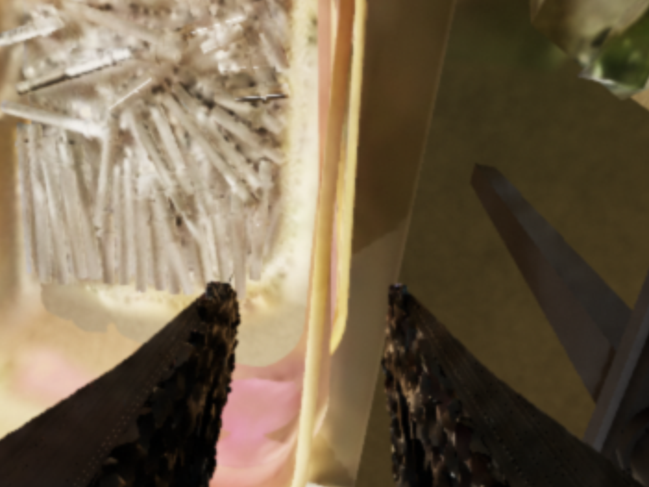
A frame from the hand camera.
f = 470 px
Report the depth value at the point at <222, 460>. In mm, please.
159 mm.

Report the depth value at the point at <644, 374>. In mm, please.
251 mm.

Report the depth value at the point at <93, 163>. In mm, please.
183 mm.

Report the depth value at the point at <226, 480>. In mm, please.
154 mm.

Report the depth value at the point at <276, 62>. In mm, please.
151 mm.

